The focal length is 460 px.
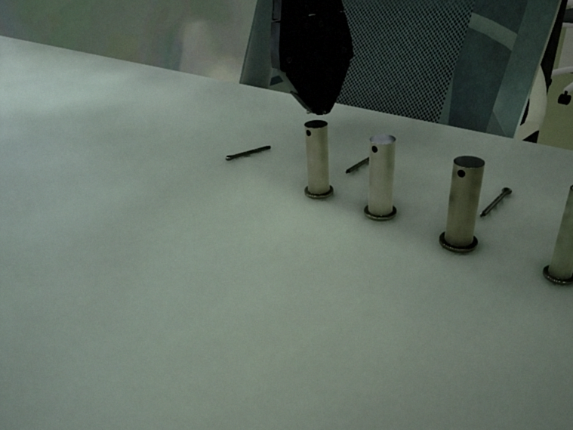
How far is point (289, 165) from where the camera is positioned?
47.5 cm

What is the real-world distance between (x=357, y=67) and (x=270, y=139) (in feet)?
0.73

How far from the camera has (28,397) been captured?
0.25m

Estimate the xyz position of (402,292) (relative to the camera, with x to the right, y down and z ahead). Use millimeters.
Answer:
(74, 50, 296)

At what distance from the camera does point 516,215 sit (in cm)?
36.3

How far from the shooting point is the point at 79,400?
9.60 inches

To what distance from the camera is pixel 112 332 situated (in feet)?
0.94

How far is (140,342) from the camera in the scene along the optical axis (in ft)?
0.91

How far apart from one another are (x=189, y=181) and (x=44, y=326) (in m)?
0.20

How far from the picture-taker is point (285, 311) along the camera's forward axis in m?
0.29

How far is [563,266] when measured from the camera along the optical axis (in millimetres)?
286

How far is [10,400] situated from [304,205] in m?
0.25

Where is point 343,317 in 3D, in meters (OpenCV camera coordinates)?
(0.034, 0.062, 0.281)

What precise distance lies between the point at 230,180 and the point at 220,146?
0.296 ft

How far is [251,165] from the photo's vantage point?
48.0 cm

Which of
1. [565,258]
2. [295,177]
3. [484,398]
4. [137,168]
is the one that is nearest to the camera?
[484,398]

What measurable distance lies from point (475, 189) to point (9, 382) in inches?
11.89

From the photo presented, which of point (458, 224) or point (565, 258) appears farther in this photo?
point (458, 224)

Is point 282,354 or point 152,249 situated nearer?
point 282,354

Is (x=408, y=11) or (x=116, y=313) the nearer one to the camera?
(x=116, y=313)

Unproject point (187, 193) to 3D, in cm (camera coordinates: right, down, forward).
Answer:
(-9.4, -2.1, 43.8)

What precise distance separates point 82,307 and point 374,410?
19.9cm

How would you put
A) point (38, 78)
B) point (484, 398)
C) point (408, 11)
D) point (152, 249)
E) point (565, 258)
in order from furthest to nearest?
point (38, 78) → point (408, 11) → point (152, 249) → point (565, 258) → point (484, 398)
